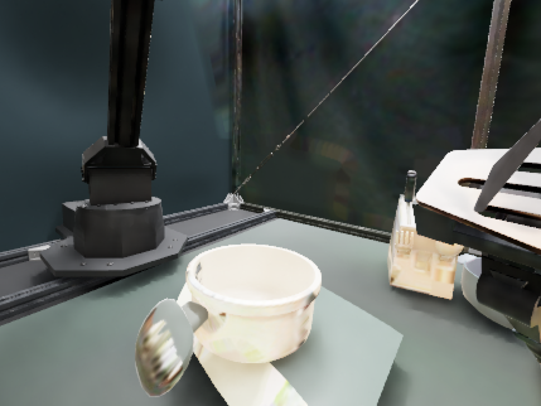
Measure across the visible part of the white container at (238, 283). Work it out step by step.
Real size ≈ 14.4 cm
Edges: (137, 338), (321, 279)
Apparent size = √((321 - 137)² + (338 - 279)²) = 193 px
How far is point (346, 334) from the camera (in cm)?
23.7
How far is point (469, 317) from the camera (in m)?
0.319
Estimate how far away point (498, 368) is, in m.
0.245
